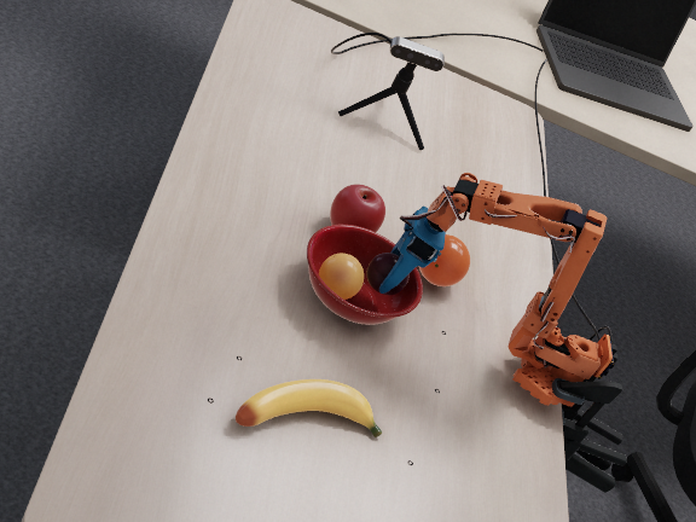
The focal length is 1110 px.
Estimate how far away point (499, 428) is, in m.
1.409
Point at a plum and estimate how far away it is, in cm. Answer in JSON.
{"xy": [383, 260], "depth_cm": 142.6}
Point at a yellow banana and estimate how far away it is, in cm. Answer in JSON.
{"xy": [260, 410], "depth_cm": 122.6}
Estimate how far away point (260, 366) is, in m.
1.315
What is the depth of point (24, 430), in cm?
200.6
